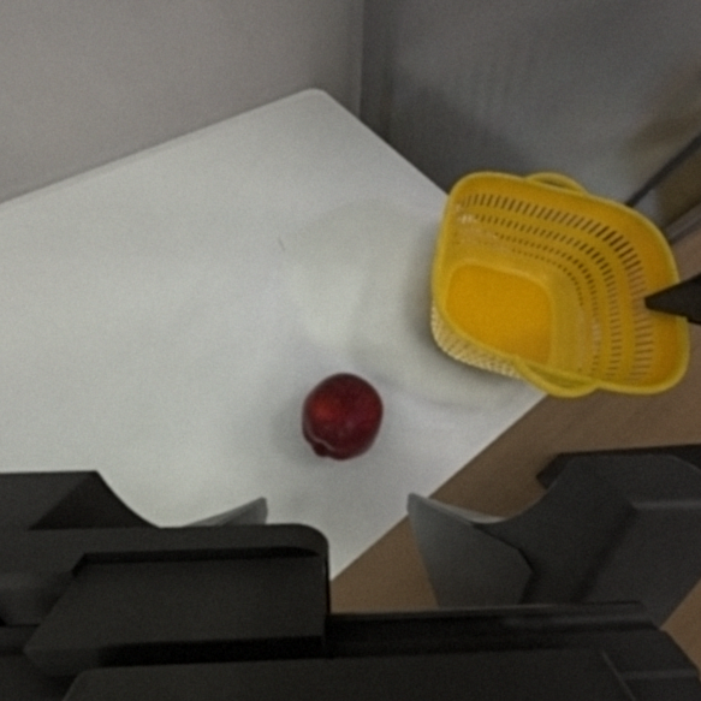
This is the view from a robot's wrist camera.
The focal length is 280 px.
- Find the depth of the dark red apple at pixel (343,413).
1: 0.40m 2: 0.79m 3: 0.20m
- 3
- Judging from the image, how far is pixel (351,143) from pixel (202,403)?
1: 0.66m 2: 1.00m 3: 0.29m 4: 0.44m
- 4
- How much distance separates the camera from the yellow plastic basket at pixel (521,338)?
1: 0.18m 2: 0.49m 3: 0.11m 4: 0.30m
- 4
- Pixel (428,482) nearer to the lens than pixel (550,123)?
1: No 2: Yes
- 2
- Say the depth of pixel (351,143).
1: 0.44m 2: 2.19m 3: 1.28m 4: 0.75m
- 1
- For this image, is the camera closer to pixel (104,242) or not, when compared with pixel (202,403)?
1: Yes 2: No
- 2
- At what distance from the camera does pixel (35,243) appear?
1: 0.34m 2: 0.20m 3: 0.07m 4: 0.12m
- 1
